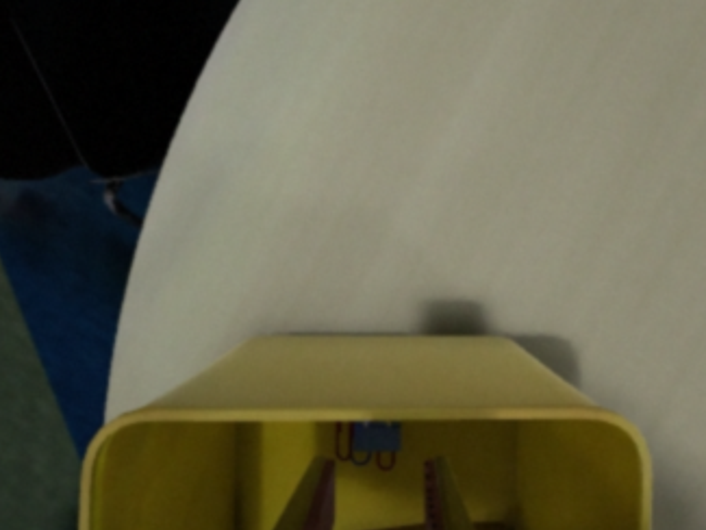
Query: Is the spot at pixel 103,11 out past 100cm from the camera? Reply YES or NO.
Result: NO
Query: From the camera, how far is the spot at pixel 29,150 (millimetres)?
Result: 556mm
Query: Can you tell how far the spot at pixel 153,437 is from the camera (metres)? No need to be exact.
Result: 0.15m
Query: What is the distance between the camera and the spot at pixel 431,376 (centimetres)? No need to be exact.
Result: 15cm
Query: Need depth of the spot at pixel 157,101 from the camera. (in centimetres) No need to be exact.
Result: 52cm
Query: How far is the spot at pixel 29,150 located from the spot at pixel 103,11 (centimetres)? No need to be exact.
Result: 17cm
